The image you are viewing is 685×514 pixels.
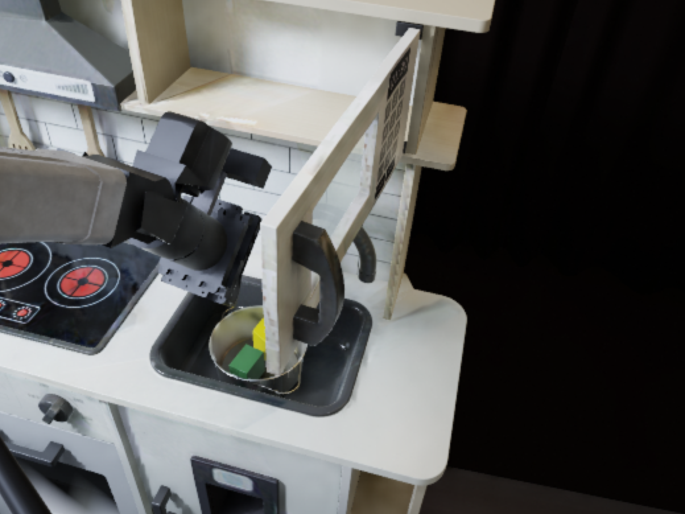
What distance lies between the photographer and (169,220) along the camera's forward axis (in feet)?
1.57

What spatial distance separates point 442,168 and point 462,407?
35.04 inches

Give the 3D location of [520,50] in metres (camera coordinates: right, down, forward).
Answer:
(0.407, -0.471, 1.358)

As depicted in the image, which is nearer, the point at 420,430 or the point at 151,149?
the point at 151,149

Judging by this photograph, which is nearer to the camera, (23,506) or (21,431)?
(23,506)

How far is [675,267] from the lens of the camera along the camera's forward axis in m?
1.60

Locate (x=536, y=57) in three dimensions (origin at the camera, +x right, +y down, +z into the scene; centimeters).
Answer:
(43.0, -44.2, 131.9)

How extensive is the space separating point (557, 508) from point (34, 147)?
1124 mm

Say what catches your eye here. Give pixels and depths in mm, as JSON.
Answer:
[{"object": "microwave door", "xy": [358, 157], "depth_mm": 454}, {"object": "oven knob", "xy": [62, 412], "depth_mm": 721}, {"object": "tap spout", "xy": [362, 237], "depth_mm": 705}]

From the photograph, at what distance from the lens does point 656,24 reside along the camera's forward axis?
1228 millimetres

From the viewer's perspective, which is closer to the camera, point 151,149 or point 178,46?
point 151,149

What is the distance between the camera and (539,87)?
1378 millimetres

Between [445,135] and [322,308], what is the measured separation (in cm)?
32.3

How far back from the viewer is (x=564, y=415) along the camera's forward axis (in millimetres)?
1342

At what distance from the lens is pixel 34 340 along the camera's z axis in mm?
719

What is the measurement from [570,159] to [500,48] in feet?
1.17

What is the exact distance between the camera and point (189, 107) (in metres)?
0.62

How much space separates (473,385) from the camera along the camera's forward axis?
1.39 m
